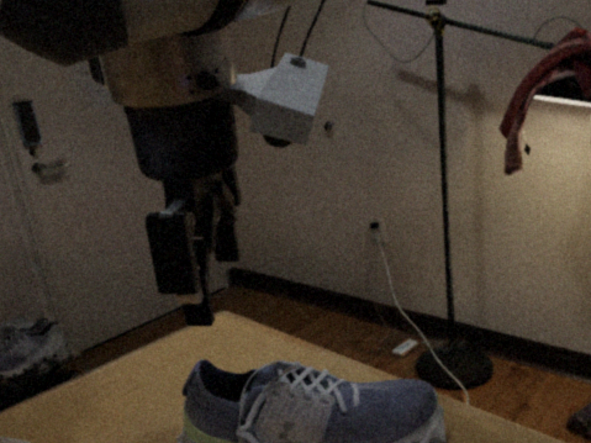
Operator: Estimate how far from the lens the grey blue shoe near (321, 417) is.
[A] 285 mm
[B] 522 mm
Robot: B
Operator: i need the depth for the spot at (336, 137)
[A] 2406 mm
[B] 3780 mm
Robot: A
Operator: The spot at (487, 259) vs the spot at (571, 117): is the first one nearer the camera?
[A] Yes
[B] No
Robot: B
